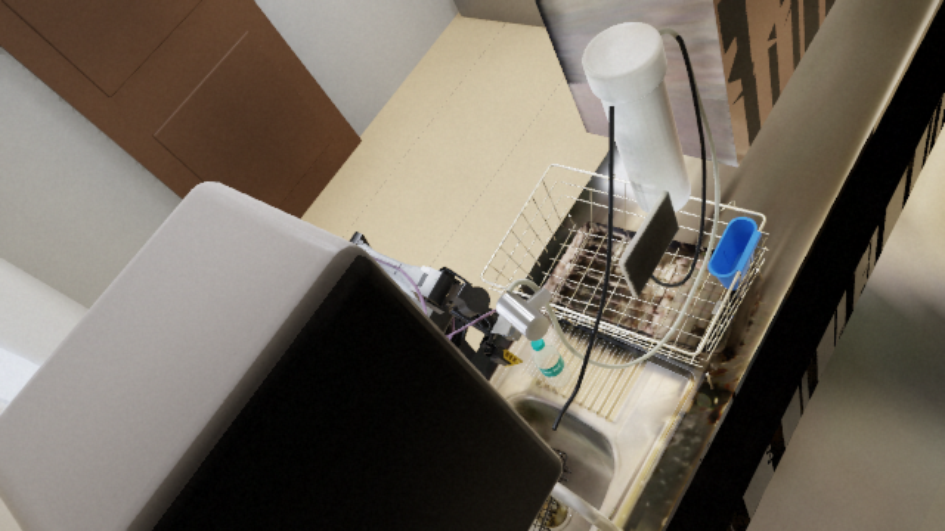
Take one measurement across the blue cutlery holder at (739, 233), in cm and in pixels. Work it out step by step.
True size: about 14.7 cm
Edge pixels: (720, 281), (751, 220)
Apparent size = sqrt((751 - 720)^2 + (281 - 220)^2) = 68 px
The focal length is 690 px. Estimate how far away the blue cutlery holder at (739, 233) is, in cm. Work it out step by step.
Depth = focal length * true size / apparent size = 690 * 14.7 / 68 = 149.2 cm
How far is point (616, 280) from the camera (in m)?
1.736
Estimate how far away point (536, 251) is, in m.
2.997
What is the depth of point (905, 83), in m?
2.407
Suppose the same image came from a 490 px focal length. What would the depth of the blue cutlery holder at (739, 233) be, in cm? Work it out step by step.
Depth = focal length * true size / apparent size = 490 * 14.7 / 68 = 105.9 cm
